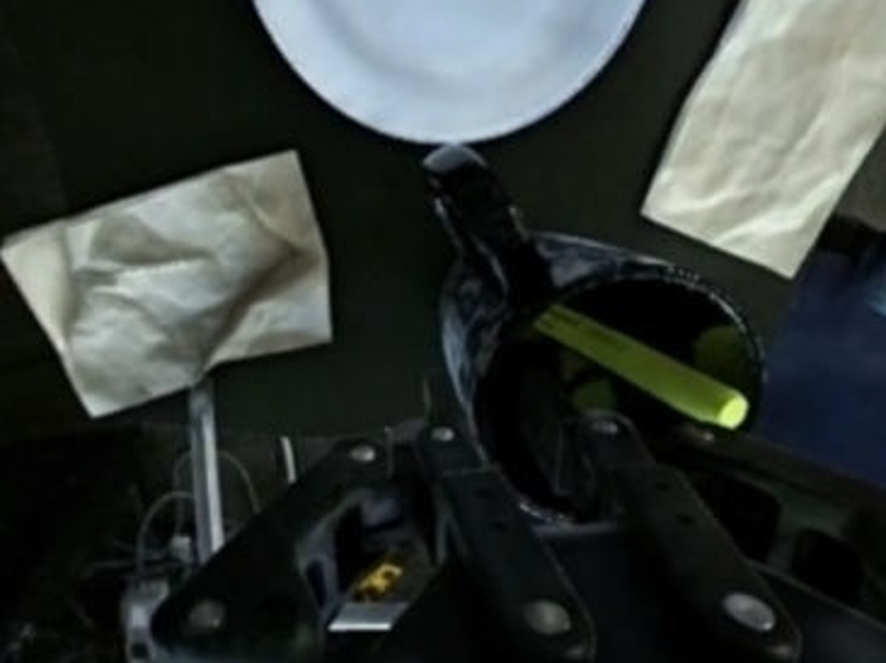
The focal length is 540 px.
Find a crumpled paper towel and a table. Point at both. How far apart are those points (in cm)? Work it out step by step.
Crumpled paper towel: pixel (136, 306), depth ~ 29.5 cm
Table: pixel (204, 460), depth ~ 28.4 cm
Offset in the image plane ~ 9.1 cm
Depth offset = 29.5 - 28.4 = 1.1 cm
Straight-line distance = sqrt(offset in the image plane**2 + depth offset**2) = sqrt(9.1**2 + 1.1**2) = 9.2 cm
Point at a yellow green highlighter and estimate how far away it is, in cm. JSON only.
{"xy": [700, 402], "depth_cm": 16.7}
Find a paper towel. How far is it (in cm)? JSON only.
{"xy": [787, 68], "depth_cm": 27.7}
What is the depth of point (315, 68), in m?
0.258
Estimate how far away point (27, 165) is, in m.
0.913
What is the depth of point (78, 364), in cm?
30.5
